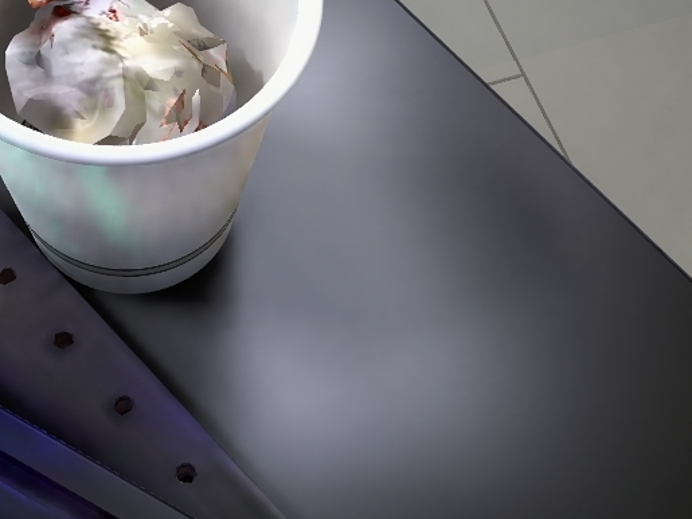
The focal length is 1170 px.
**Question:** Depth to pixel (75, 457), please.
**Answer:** 28.8 cm

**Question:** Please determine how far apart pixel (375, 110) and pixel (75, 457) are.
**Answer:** 15.7 cm

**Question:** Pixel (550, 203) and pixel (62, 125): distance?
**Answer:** 16.6 cm

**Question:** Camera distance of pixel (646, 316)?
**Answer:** 36.8 cm

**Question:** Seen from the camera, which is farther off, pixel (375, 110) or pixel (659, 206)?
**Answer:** pixel (659, 206)

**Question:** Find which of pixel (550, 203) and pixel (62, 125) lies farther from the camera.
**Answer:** pixel (550, 203)

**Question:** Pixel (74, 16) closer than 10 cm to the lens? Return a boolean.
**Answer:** false

